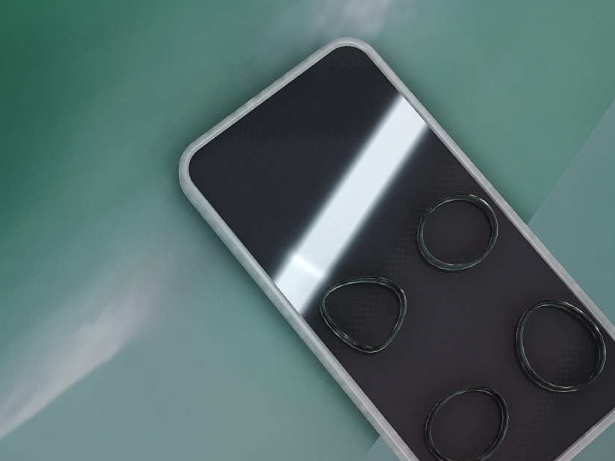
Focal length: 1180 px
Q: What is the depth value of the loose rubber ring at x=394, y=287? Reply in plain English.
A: The loose rubber ring at x=394, y=287 lies at roughly 389mm from the camera.
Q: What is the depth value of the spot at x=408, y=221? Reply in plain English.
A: The spot at x=408, y=221 lies at roughly 400mm from the camera.
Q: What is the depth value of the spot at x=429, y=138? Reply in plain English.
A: The spot at x=429, y=138 lies at roughly 408mm from the camera.
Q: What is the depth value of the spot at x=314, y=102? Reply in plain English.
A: The spot at x=314, y=102 lies at roughly 408mm from the camera.
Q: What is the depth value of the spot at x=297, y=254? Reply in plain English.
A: The spot at x=297, y=254 lies at roughly 394mm from the camera.
